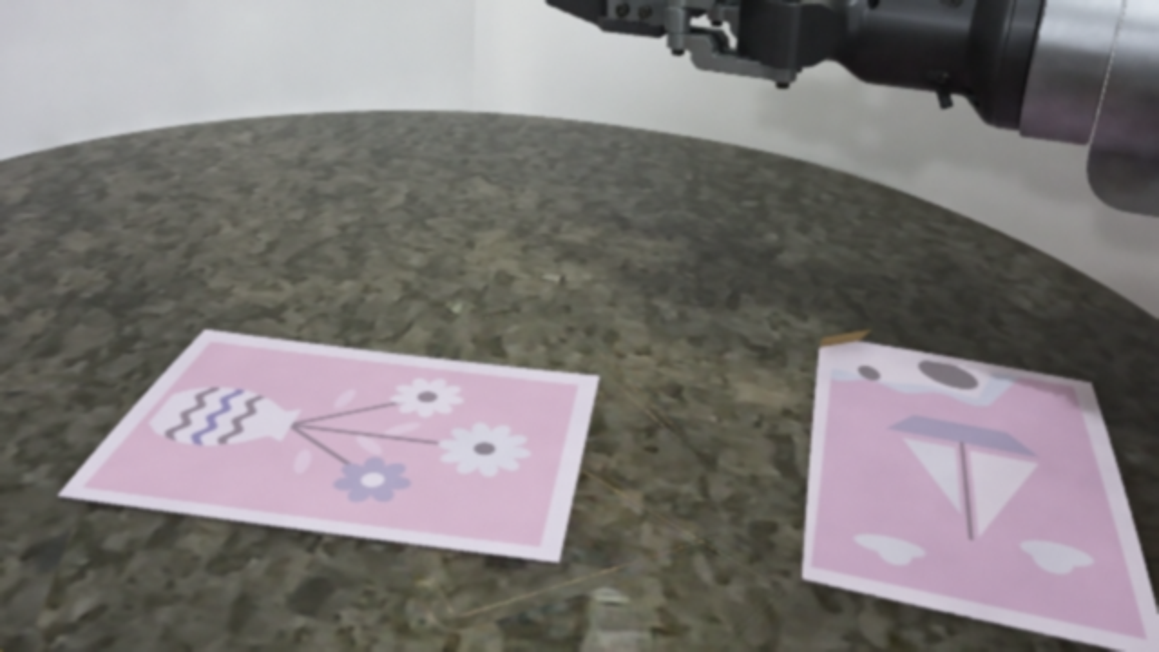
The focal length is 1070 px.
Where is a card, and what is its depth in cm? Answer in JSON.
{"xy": [926, 491], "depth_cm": 42.6}
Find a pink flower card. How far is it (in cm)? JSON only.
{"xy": [368, 430], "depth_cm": 44.0}
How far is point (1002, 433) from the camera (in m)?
0.467
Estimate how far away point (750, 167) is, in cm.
76.0
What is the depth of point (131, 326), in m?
0.508
